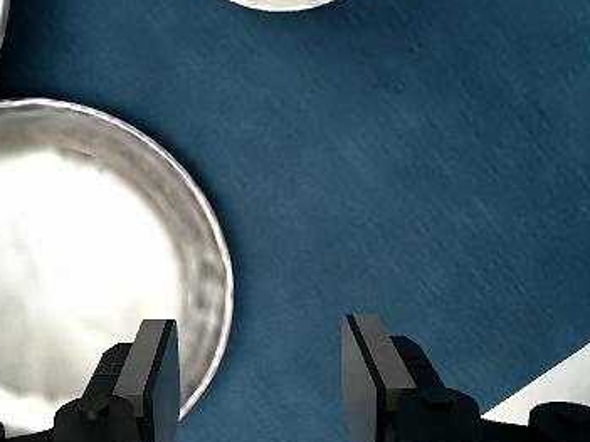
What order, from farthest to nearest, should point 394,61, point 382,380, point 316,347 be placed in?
point 316,347, point 394,61, point 382,380

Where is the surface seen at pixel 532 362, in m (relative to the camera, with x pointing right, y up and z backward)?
(0.090, -0.054, -0.287)

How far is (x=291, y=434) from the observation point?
28.9cm

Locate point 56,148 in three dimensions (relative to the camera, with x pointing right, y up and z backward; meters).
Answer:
(-0.084, 0.026, -0.256)

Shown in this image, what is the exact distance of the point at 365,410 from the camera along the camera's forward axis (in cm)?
13.2

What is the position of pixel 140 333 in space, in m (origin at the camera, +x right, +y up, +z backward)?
(-0.030, -0.022, -0.143)

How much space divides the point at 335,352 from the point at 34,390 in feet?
0.382

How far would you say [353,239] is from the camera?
0.272m

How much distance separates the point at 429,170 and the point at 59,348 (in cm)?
15.2

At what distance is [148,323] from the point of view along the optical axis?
149 millimetres

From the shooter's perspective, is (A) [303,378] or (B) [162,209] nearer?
(B) [162,209]

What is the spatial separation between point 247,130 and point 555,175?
4.36 inches

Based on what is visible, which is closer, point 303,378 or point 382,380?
point 382,380

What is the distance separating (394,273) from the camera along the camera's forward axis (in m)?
0.276

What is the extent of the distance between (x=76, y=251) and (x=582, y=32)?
0.193 m

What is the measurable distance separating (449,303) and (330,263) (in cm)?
4.7

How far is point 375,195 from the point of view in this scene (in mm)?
269

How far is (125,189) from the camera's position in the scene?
0.261 m

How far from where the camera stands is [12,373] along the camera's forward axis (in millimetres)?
276

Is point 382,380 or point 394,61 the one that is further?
point 394,61

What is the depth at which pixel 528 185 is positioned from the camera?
27.1cm

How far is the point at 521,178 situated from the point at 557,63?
41 millimetres

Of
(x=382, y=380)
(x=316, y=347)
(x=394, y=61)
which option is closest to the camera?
(x=382, y=380)
